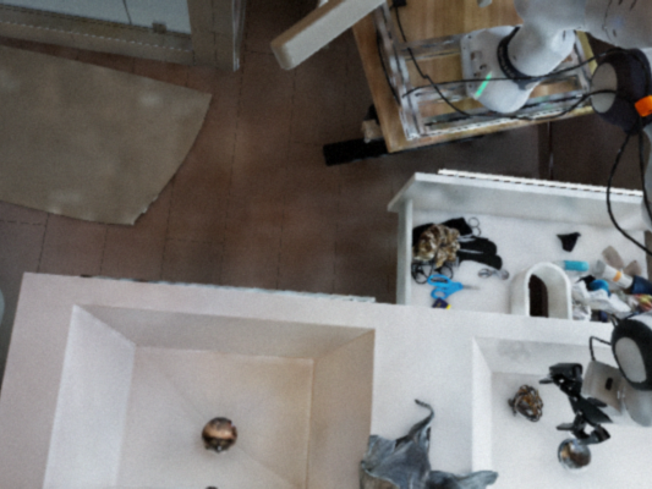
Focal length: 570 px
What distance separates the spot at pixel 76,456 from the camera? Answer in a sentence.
From the viewpoint of this photo, the spot at pixel 76,456 is 0.99 metres away.
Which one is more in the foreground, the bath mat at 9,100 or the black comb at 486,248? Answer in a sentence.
The nearer to the camera, of the bath mat at 9,100 and the black comb at 486,248, is the black comb.
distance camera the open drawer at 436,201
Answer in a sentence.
The open drawer at 436,201 appears at a camera distance of 1.37 metres.
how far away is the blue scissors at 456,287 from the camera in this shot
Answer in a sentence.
From where the picture was taken, the blue scissors at 456,287 are about 1.39 metres away.
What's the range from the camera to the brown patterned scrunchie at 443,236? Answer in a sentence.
The brown patterned scrunchie at 443,236 sits 1.36 metres from the camera.
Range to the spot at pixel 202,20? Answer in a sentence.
The photo places the spot at pixel 202,20 at a depth of 1.82 metres.
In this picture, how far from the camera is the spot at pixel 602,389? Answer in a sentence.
In camera coordinates, the spot at pixel 602,389 has a depth of 0.93 metres.
